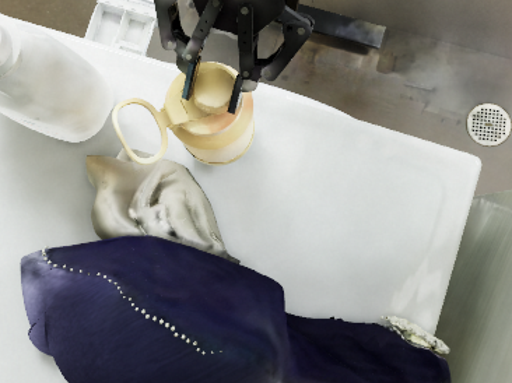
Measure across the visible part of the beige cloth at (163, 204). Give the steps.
Physical size ≈ 10.2 cm
Opposite edges: (158, 236), (172, 160)
Size in pixels = √((172 - 158)² + (236 - 160)²) = 77 px
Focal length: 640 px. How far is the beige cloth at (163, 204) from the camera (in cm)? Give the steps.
Distance from the camera = focal length · physical size / size in pixels = 640 · 10.2 / 77 = 84.8 cm
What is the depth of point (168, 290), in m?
0.74
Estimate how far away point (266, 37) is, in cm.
203.7
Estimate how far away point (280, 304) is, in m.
0.74
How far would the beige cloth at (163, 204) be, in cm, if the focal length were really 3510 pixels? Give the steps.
Distance from the camera = focal length · physical size / size in pixels = 3510 · 10.2 / 77 = 465.0 cm
